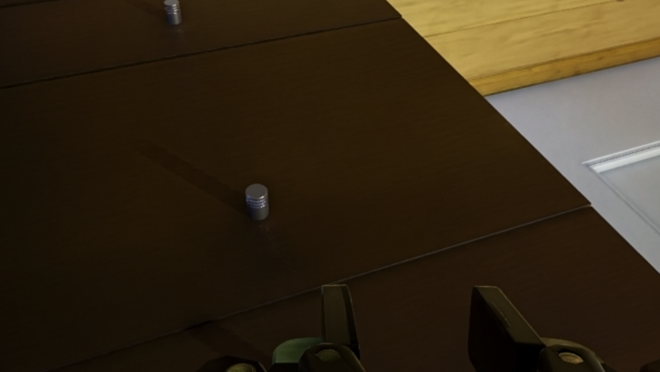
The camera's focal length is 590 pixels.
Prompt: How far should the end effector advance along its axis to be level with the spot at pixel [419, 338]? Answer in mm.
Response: 87 mm or so.

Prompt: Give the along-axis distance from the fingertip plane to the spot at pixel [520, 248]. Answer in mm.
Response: Approx. 133 mm.

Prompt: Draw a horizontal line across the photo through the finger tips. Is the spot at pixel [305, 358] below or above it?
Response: In the photo, the spot at pixel [305, 358] is below the finger tips.

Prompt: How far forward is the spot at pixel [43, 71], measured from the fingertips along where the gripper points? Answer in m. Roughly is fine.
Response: About 0.27 m, forward only.

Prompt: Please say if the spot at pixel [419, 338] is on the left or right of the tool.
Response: Right, judging by the image.

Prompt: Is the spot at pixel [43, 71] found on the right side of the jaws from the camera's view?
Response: no

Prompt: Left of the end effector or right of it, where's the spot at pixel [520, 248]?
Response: Right.

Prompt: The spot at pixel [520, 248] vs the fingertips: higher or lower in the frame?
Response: The spot at pixel [520, 248] is higher in the frame.

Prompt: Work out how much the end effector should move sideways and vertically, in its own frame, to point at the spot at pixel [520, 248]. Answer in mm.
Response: Aligning the claw with the spot at pixel [520, 248] in the tool frame takes 81 mm to the right and 27 mm down.

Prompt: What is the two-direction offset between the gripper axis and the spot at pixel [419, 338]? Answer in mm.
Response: Move 22 mm to the right and 53 mm down.

